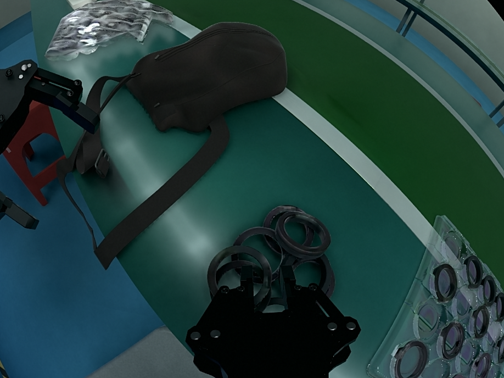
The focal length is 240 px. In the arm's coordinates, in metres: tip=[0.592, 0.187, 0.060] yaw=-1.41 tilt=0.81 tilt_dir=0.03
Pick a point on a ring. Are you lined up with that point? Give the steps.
Ring: at (266, 282)
Going straight down, the gripper lands at: (255, 277)
Error right in the image ~ 0.005 m
Error up in the image ~ -0.006 m
Image right, in the arm's axes = (cos(yaw), sin(yaw)) = (cos(-1.41), sin(-1.41)) = (0.160, -0.987)
Image up, in the arm's axes = (-sin(yaw), cos(yaw)) = (0.987, 0.160)
Move = error right * image right + error up * image up = 0.005 * (0.160, -0.987) + (-0.006) * (0.987, 0.160) = (-0.005, -0.006) m
New position = tip + move = (0.592, 0.187) + (-0.005, -0.006) = (0.587, 0.181) m
Length of the move = sqrt((-0.005)**2 + (-0.006)**2) = 0.008 m
Lined up (within 0.02 m)? 0.008 < 0.02, so yes
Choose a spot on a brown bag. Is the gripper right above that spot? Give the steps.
Brown bag: at (198, 81)
Going straight down, the gripper lands at: (255, 277)
Error right in the image ~ -0.076 m
Error up in the image ~ 0.230 m
Image right, in the arm's axes = (cos(yaw), sin(yaw)) = (cos(-1.41), sin(-1.41)) = (0.160, -0.987)
Image up, in the arm's axes = (-sin(yaw), cos(yaw)) = (0.987, 0.160)
Move = error right * image right + error up * image up = -0.076 * (0.160, -0.987) + 0.230 * (0.987, 0.160) = (0.215, 0.112) m
New position = tip + move = (0.592, 0.187) + (0.215, 0.112) = (0.807, 0.299) m
Length of the move = sqrt(0.215**2 + 0.112**2) = 0.242 m
Lined up (within 0.02 m)? 0.242 >= 0.02, so no
